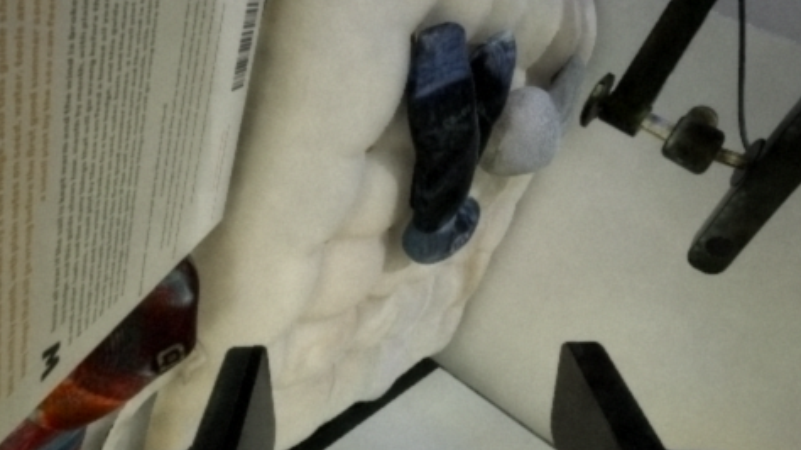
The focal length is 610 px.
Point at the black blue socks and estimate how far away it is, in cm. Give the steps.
Pixel: (479, 82)
Edge pixels: (429, 263), (466, 43)
Apparent span = √((466 − 429)² + (263 − 43)²) = 223 px
Physical span ≈ 14.5 cm
Distance = focal length × physical span / apparent span = 610 × 14.5 / 223 = 39.7 cm
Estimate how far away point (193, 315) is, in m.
0.280
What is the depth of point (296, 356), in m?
0.410
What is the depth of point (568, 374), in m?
0.108
